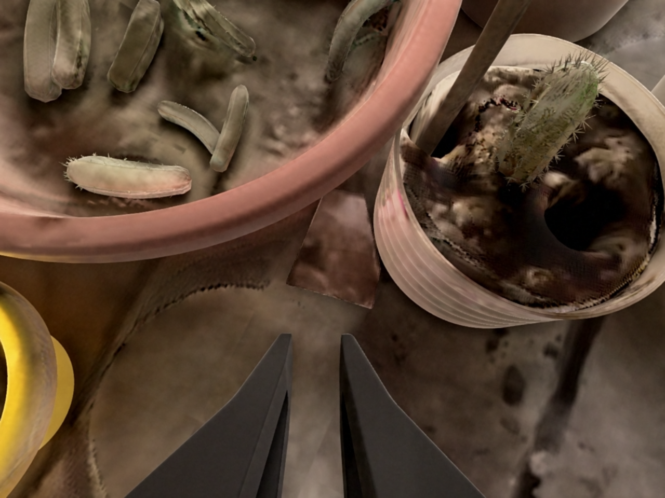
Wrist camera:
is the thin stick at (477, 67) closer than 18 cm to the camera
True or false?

true

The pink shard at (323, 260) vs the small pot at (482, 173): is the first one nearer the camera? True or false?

false

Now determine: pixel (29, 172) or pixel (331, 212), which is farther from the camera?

pixel (331, 212)

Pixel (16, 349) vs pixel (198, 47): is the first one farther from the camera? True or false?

false

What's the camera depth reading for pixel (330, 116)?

13.1 cm

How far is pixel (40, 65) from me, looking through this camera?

11.5 cm

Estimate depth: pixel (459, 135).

12.9 cm

